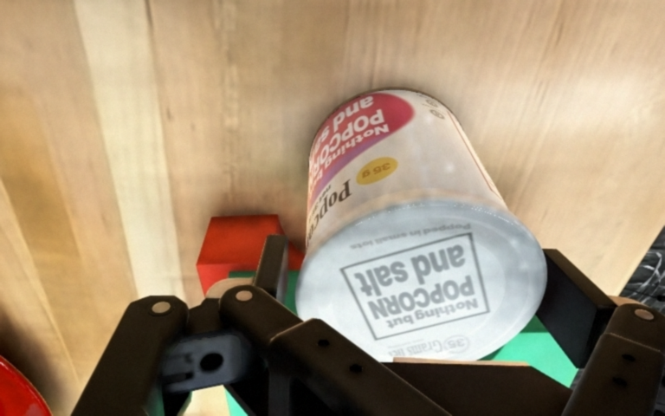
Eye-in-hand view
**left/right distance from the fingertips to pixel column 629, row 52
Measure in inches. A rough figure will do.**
4 to the right

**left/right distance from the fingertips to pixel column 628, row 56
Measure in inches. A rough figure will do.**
4 to the right

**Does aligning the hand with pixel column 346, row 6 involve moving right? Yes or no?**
No.

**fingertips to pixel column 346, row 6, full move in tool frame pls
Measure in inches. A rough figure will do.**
1 to the left, then 3 up, then 2 forward

